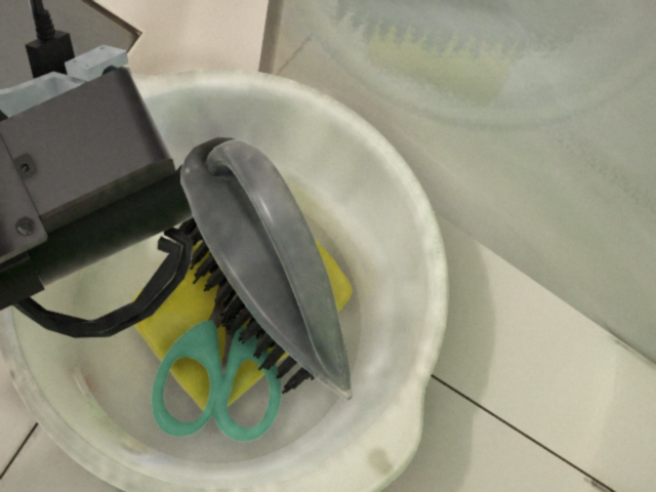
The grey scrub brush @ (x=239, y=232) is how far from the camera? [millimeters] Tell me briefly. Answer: Looks like 983 mm.
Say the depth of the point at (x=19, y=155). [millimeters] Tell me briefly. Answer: It's roughly 700 mm from the lens.
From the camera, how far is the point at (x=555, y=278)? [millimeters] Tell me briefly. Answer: Approximately 1033 mm.
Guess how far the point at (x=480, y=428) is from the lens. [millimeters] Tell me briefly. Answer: Close to 1030 mm.
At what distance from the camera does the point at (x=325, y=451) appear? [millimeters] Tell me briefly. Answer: Around 974 mm.
